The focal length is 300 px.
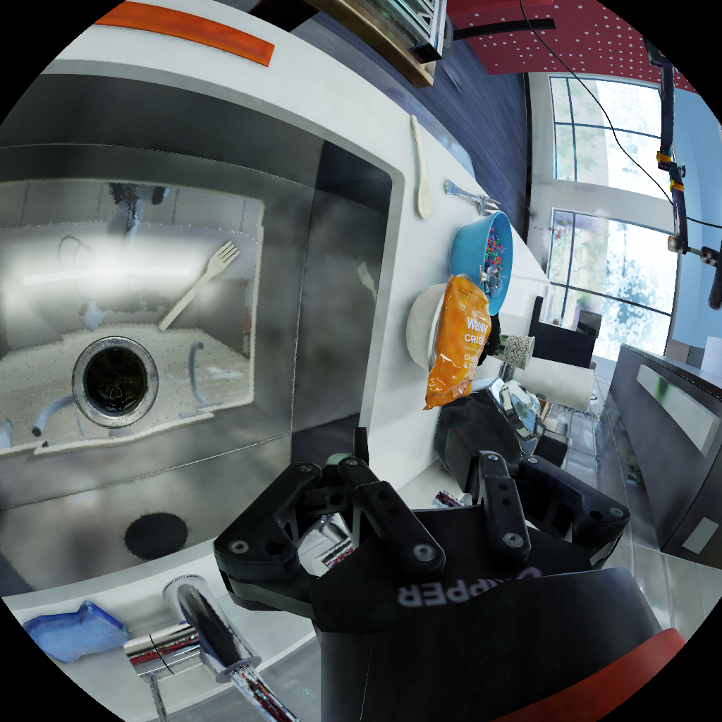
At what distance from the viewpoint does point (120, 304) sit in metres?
0.26

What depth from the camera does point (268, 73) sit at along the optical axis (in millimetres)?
147

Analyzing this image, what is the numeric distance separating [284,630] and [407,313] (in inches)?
16.57

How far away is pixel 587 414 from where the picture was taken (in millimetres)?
1072

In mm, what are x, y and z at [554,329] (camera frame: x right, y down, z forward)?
(864, -140, 1127)

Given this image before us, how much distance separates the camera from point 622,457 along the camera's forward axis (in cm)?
69.2

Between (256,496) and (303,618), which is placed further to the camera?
(256,496)

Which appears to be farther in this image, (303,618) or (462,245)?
(462,245)

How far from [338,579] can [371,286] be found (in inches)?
13.11

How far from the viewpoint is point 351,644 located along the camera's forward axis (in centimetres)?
3.6

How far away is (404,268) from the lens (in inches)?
13.73

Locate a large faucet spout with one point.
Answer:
(250, 678)

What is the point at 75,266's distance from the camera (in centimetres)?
20.3

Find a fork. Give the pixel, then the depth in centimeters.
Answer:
(214, 263), 33.2 centimeters

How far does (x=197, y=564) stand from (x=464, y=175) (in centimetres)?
65.0

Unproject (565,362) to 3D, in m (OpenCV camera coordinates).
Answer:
(0.913, 0.008, 1.107)

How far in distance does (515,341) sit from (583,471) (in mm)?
442

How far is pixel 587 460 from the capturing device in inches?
27.14

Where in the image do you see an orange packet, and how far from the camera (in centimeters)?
(453,360), 33.3 centimeters

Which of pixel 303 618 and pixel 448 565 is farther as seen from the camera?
pixel 303 618
